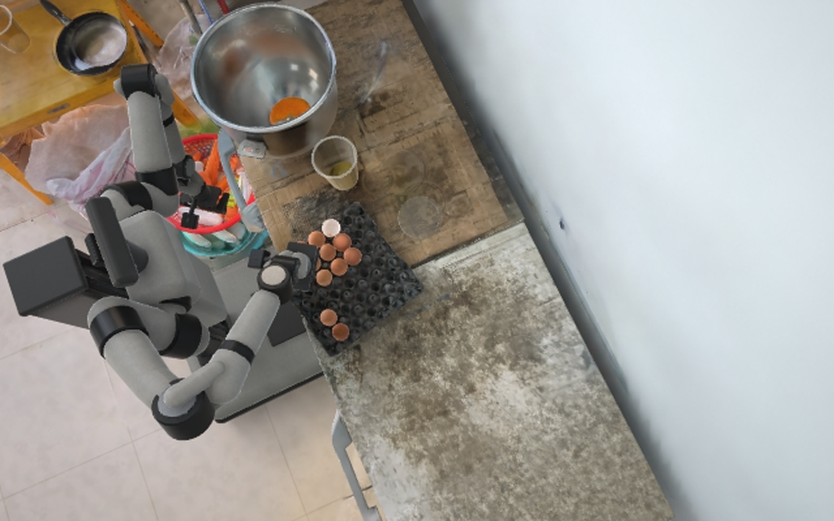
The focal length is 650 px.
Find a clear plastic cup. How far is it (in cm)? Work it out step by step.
Location: (335, 166)
Opposite edges: (332, 135), (336, 188)
Size in pixels = sqrt((336 - 332)^2 + (188 - 135)^2) = 53 px
Physical size: about 13.8 cm
Distance = focal length * physical size / size in pixels = 650 * 13.8 / 53 = 169.2 cm
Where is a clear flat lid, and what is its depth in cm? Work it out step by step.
Location: (420, 218)
Opposite edges: (398, 218), (442, 218)
Size in pixels = 442 - 398 = 44 px
Physical size: about 11.2 cm
Distance = focal length * physical size / size in pixels = 650 * 11.2 / 44 = 165.5 cm
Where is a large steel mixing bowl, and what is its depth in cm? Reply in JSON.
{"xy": [282, 112], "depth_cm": 170.4}
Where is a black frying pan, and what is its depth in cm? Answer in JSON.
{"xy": [65, 39], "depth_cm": 212.8}
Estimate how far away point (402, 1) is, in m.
1.802
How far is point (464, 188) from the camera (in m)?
1.664
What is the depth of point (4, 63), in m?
2.130
